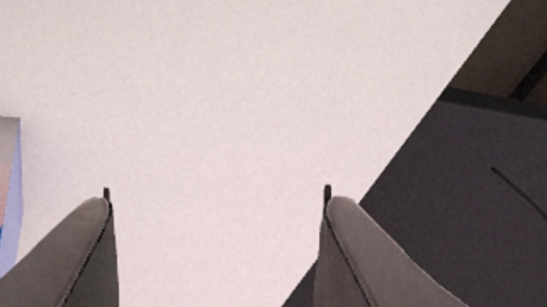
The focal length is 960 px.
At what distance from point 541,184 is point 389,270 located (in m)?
0.98

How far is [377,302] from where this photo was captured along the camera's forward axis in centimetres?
10.0

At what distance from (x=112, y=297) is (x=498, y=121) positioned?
859 millimetres

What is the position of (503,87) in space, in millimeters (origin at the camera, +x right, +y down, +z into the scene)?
(374, -108, 1595)

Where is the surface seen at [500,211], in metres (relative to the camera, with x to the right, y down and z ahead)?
(0.250, 0.064, 1.089)

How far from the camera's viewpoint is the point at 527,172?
1.03m

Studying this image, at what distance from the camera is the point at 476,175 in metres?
1.03

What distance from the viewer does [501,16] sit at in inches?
57.40

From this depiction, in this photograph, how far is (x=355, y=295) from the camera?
0.11 m

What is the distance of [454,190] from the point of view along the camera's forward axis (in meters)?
1.05

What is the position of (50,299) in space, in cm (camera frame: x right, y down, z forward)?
(-2.3, 1.5, 9.9)

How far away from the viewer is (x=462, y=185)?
104.5cm

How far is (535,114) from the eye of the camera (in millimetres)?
960

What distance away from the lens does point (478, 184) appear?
3.424ft

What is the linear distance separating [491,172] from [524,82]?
584 mm
